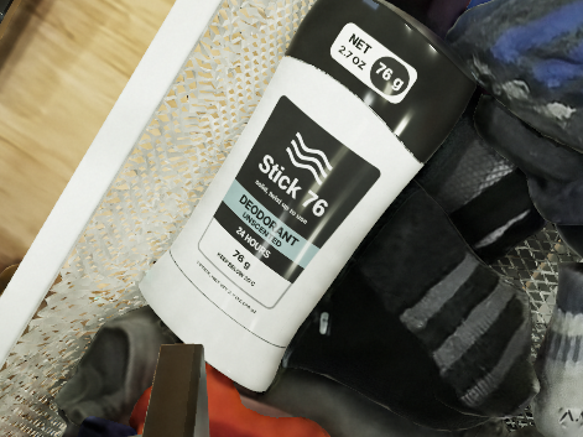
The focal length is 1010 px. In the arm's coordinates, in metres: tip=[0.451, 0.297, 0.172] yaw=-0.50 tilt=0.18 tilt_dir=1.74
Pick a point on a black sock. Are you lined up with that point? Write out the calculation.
Black sock: pixel (384, 358)
Going straight down, the gripper lands at: (391, 194)
Error right in the image ≈ -0.001 m
Error up in the image ≈ -0.064 m
Image right, in the arm's axes = (cos(yaw), sin(yaw)) = (cos(-0.50), sin(-0.50)) = (0.878, -0.479)
Image up, in the arm's axes = (-sin(yaw), cos(yaw)) = (0.479, 0.878)
Move = error right * image right + error up * image up = -0.001 * (0.878, -0.479) + (-0.064) * (0.479, 0.878) = (-0.032, -0.056) m
Target = tip + move = (0.451, 0.297) + (-0.032, -0.056) = (0.419, 0.241) m
Length of the move = sqrt((-0.032)^2 + (-0.056)^2) = 0.064 m
Lined up (within 0.02 m)? 0.064 >= 0.02, so no
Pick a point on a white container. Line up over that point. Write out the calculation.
White container: pixel (291, 230)
Going straight down, the gripper lands at: (391, 194)
Error right in the image ≈ -0.036 m
Error up in the image ≈ -0.013 m
Image right, in the arm's axes = (cos(yaw), sin(yaw)) = (cos(-0.50), sin(-0.50)) = (0.878, -0.479)
Image up, in the arm's axes = (-sin(yaw), cos(yaw)) = (0.479, 0.878)
Move = error right * image right + error up * image up = -0.036 * (0.878, -0.479) + (-0.013) * (0.479, 0.878) = (-0.038, 0.006) m
Target = tip + move = (0.451, 0.297) + (-0.038, 0.006) = (0.413, 0.303) m
Length of the move = sqrt((-0.038)^2 + 0.006^2) = 0.038 m
Lined up already (within 0.02 m)? 0.038 >= 0.02, so no
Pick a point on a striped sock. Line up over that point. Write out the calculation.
Striped sock: pixel (489, 331)
Going straight down, the gripper lands at: (391, 194)
Error right in the image ≈ 0.036 m
Error up in the image ≈ -0.051 m
Image right, in the arm's axes = (cos(yaw), sin(yaw)) = (cos(-0.50), sin(-0.50)) = (0.878, -0.479)
Image up, in the arm's axes = (-sin(yaw), cos(yaw)) = (0.479, 0.878)
Move = error right * image right + error up * image up = 0.036 * (0.878, -0.479) + (-0.051) * (0.479, 0.878) = (0.007, -0.062) m
Target = tip + move = (0.451, 0.297) + (0.007, -0.062) = (0.458, 0.235) m
Length of the move = sqrt(0.007^2 + (-0.062)^2) = 0.062 m
Lined up already (within 0.02 m)? 0.062 >= 0.02, so no
